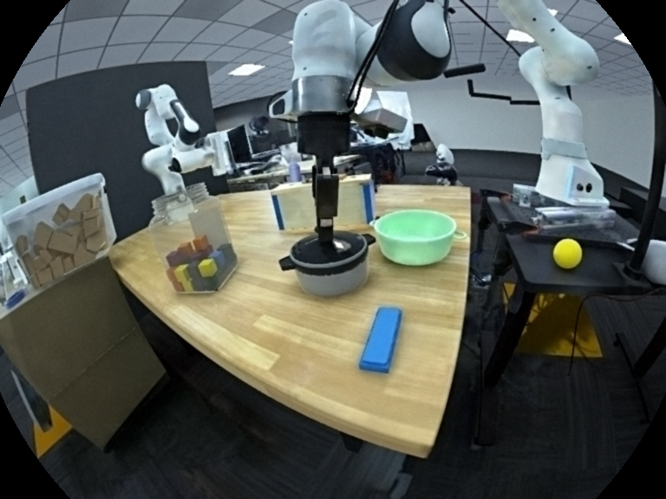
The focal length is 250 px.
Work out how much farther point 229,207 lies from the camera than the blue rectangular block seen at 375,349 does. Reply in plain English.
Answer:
Estimated 85.8 centimetres.
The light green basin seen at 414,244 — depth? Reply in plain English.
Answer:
About 38.4 centimetres.
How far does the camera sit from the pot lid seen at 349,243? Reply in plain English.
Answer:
It's roughly 37.4 centimetres from the lens.
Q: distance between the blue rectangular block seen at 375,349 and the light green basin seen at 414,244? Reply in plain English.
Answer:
Just about 19.5 centimetres.
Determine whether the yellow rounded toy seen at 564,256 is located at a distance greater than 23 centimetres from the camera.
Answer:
Yep.
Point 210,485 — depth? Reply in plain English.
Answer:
Estimated at 56.7 centimetres.
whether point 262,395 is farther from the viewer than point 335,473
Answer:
Yep.
